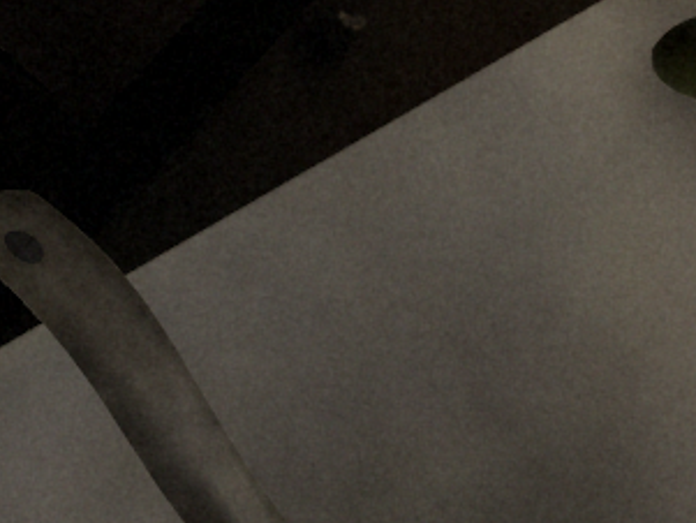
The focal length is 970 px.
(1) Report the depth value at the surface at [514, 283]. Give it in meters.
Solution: 0.32 m.
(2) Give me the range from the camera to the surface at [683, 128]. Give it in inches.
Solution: 13 in.
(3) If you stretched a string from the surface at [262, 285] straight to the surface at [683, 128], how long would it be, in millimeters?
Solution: 155 mm.
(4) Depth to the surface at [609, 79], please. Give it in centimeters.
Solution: 33 cm.
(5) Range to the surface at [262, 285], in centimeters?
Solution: 34 cm.
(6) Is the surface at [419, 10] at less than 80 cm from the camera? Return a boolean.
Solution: False
